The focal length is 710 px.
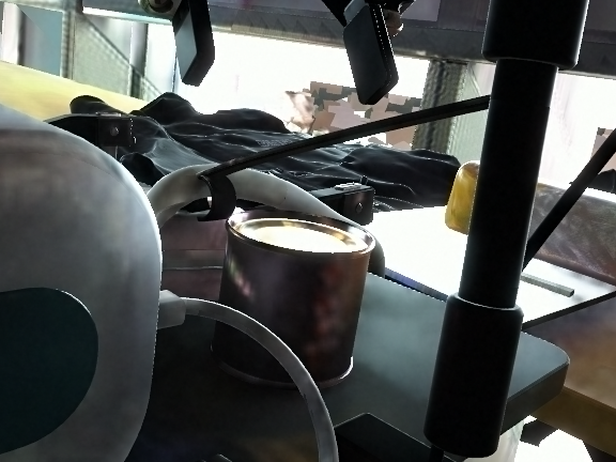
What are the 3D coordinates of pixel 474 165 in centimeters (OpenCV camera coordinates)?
(13.8, -5.4, 58.7)

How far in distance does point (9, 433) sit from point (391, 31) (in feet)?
0.731

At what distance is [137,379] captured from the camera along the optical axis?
0.171m

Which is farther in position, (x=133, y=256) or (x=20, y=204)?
(x=133, y=256)

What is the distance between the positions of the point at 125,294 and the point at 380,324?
19.8 centimetres

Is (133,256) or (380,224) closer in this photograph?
(133,256)

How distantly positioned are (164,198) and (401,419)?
0.119 m

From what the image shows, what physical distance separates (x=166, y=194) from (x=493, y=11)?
140 mm

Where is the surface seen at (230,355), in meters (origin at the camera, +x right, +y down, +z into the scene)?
(-0.029, 0.047, 0.267)

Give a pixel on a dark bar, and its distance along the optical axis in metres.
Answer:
(528, 278), 0.491 metres

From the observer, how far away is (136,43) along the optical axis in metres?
1.811

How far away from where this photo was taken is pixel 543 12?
17.2cm

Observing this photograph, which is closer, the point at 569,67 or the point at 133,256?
the point at 133,256

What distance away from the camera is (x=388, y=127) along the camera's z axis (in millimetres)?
250

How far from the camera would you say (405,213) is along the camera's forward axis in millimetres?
635

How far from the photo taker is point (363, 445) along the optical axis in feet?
0.707

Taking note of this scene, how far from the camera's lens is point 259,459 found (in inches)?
8.60

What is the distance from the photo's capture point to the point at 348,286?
26.2cm
